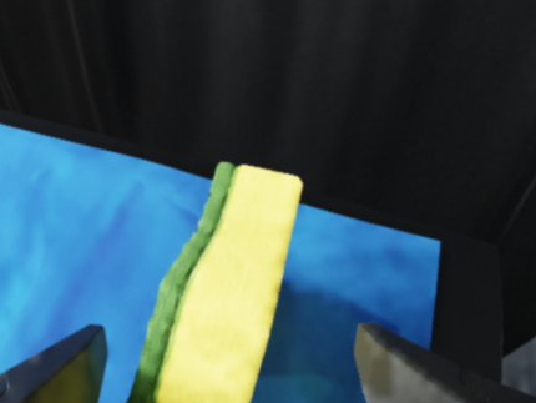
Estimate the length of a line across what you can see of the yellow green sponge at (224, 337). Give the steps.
True span ~ 2.9 cm
Opposite edges: (152, 316), (265, 350)
Span in pixels = sqrt((265 - 152)**2 + (350 - 316)**2) = 118 px
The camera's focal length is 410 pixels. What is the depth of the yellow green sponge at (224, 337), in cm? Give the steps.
Depth = focal length * true span / span in pixels = 410 * 2.9 / 118 = 10.1 cm
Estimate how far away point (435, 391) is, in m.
0.064
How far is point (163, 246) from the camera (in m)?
0.198
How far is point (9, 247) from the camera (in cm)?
19.4
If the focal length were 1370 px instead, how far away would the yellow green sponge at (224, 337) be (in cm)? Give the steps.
Depth = focal length * true span / span in pixels = 1370 * 2.9 / 118 = 33.7 cm
